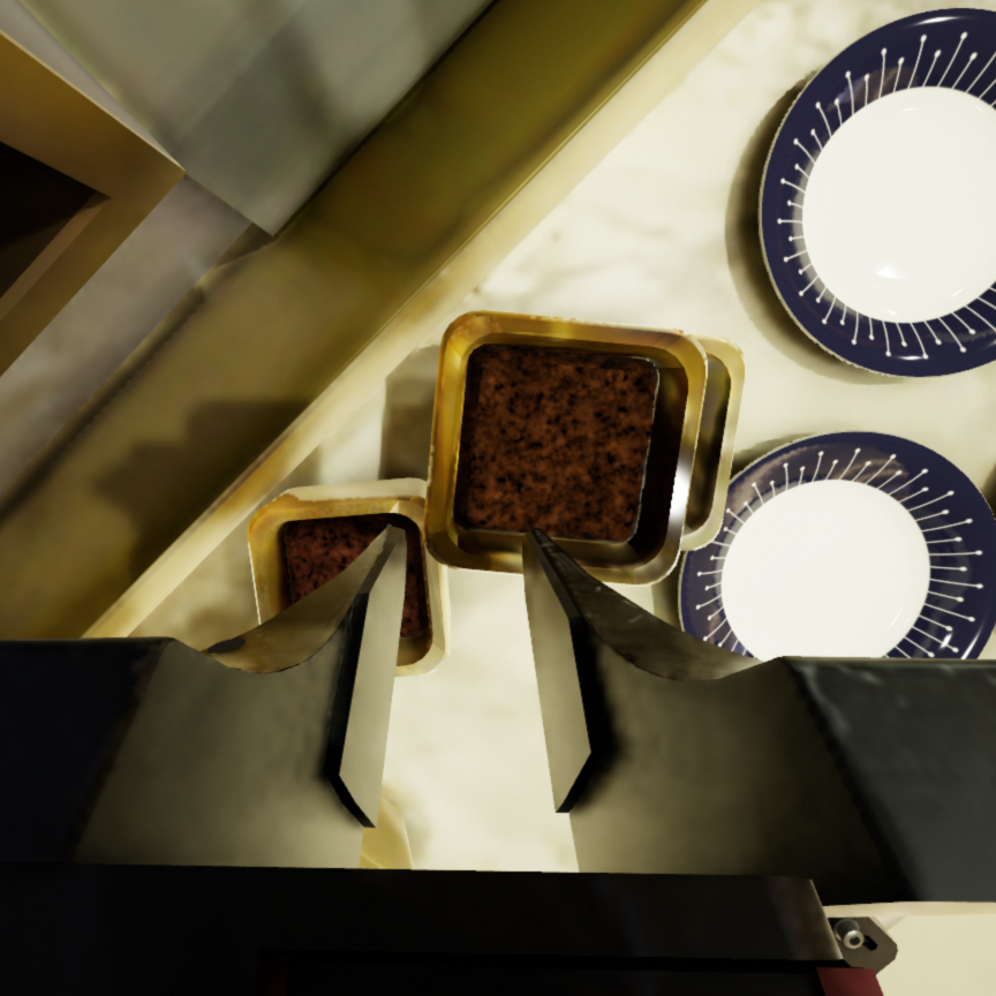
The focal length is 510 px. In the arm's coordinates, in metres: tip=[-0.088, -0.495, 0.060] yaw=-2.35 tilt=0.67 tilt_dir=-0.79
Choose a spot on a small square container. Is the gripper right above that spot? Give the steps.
Small square container: pixel (528, 434)
Spot straight below the gripper: (459, 483)
Offset right in the image ≈ 0.024 m
Offset up in the image ≈ 0.020 m
Image right, in the arm's axes = (cos(yaw), sin(yaw)) = (cos(-2.35), sin(-2.35)) = (-0.703, -0.711)
Image up, in the arm's axes = (-sin(yaw), cos(yaw)) = (0.711, -0.703)
Move = offset right × image right + offset up × image up = 0.024 × (-0.703, -0.711) + 0.020 × (0.711, -0.703) = (-0.003, -0.031) m
Target = tip + move = (-0.088, -0.495) + (-0.003, -0.031) = (-0.091, -0.526) m
Length of the move = √((-0.003)² + (-0.031)²) = 0.031 m
Lined up (within 0.02 m)? 0.031 ≥ 0.02, so no
